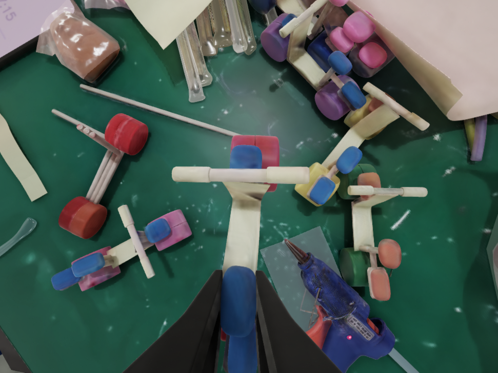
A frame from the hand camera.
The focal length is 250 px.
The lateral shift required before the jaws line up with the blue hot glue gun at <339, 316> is 8.4 centimeters to the right.
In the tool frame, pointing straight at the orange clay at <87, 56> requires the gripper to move up.
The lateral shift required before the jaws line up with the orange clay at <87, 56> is 14.5 centimeters to the left.
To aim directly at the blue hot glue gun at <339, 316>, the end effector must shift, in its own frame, down.
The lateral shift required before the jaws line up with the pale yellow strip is 22.6 centimeters to the left.
